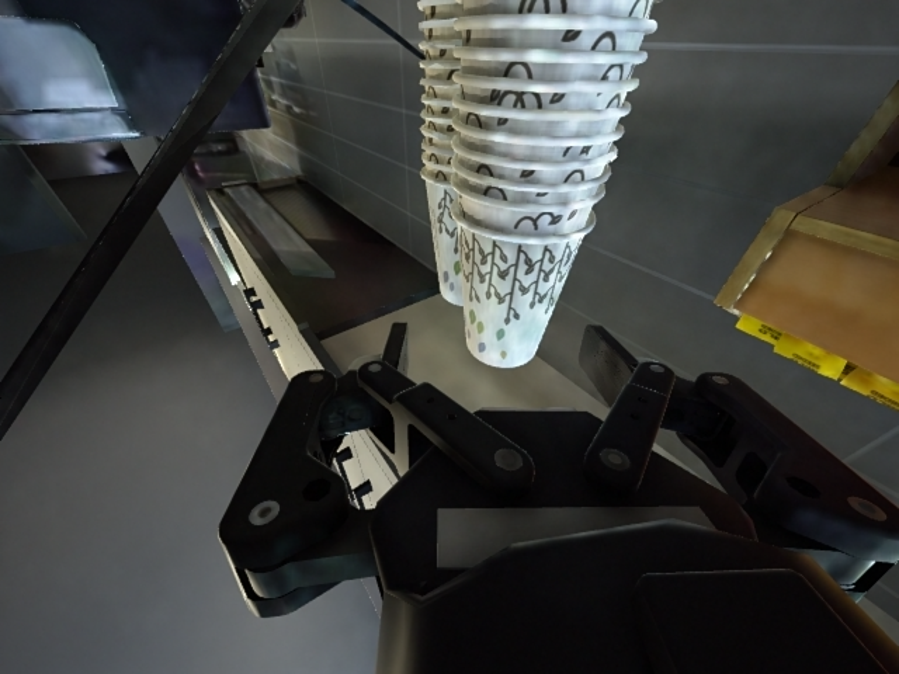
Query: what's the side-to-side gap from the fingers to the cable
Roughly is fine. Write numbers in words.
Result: left: nine centimetres
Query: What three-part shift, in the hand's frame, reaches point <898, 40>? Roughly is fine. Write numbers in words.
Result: right: twenty-eight centimetres, up: fifteen centimetres and forward: twelve centimetres
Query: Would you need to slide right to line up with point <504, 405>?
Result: yes
